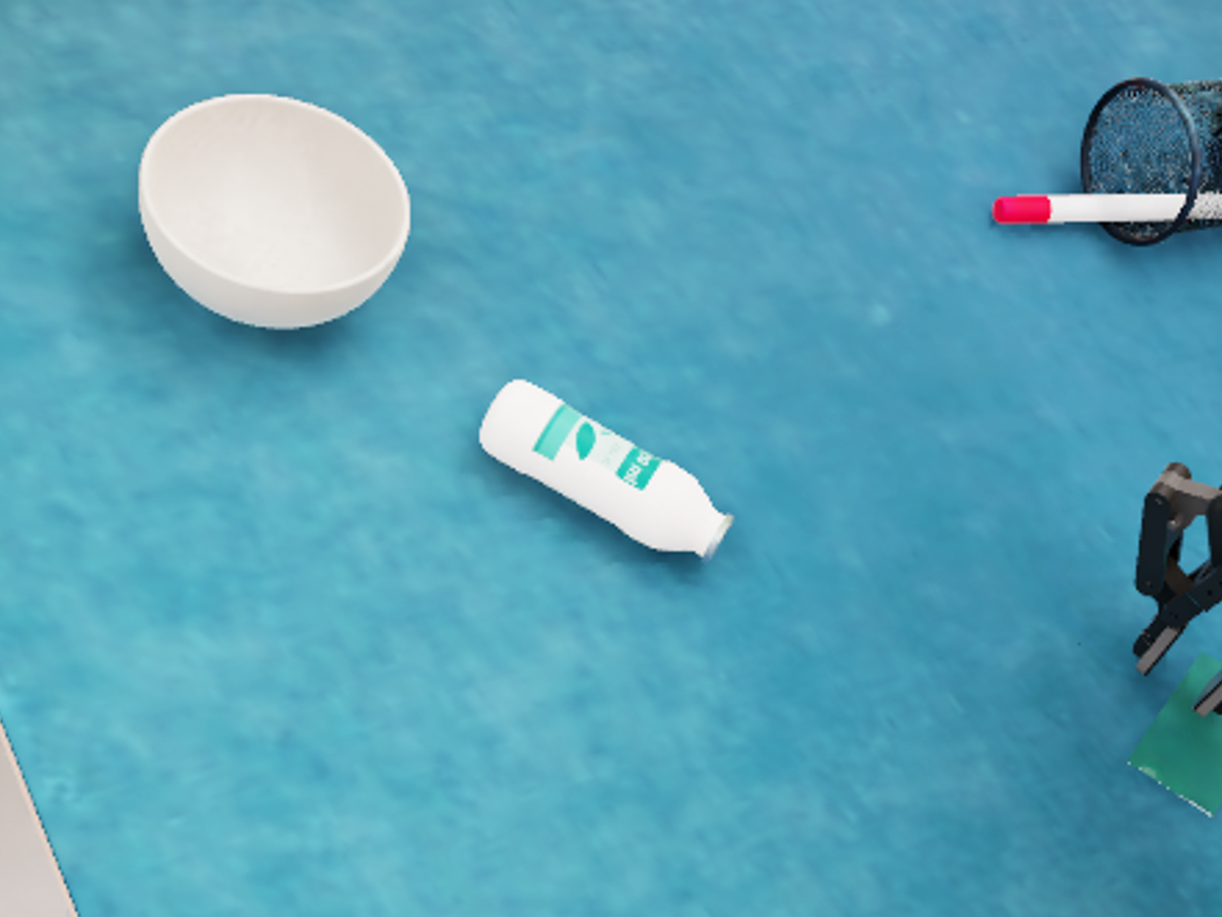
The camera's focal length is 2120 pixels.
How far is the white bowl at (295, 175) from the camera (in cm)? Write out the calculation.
True size ≈ 11.9 cm
Edge pixels: (141, 210), (410, 210)
Size in pixels = 410 - 141 = 269 px
Depth = focal length · true size / size in pixels = 2120 · 11.9 / 269 = 93.8 cm
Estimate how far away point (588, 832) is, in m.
0.875
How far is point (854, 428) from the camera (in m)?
1.043
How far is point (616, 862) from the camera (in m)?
0.870
